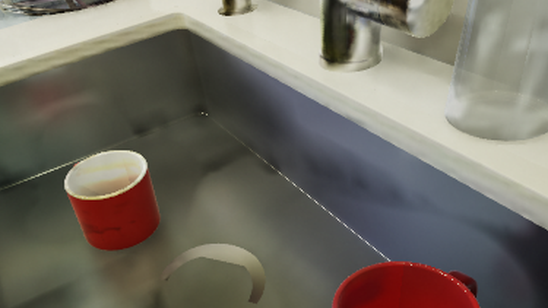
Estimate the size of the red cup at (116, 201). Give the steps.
True size ≈ 10.9 cm
Edges: (97, 154), (134, 246)
Size in pixels = sqrt((134 - 97)^2 + (246 - 154)^2) = 99 px
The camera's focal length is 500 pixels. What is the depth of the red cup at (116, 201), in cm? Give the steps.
Depth = focal length * true size / size in pixels = 500 * 10.9 / 99 = 55.1 cm
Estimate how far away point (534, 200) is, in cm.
28.6
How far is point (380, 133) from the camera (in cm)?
38.5
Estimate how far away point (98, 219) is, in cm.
50.1
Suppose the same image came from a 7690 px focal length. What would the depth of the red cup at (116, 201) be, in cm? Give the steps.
Depth = focal length * true size / size in pixels = 7690 * 10.9 / 99 = 846.7 cm
